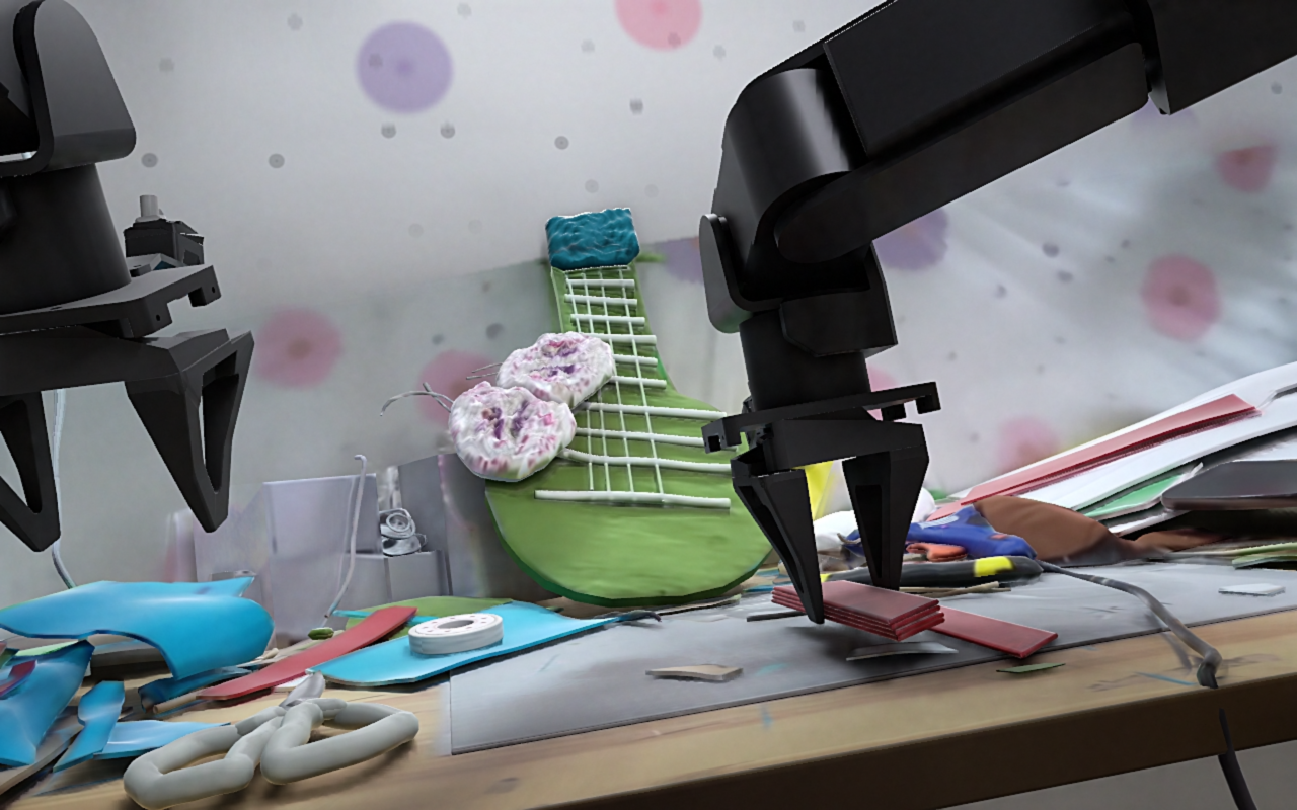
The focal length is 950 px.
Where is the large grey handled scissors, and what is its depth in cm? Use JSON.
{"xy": [292, 726], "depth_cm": 33.7}
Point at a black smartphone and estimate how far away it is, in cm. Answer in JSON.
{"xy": [1251, 483], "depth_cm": 58.1}
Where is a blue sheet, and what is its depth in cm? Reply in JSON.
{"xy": [346, 668], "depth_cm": 51.7}
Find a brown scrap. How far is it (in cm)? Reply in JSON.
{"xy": [1088, 539], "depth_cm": 61.3}
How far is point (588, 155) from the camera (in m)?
0.916
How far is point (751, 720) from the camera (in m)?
0.342
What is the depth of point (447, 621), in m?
0.555
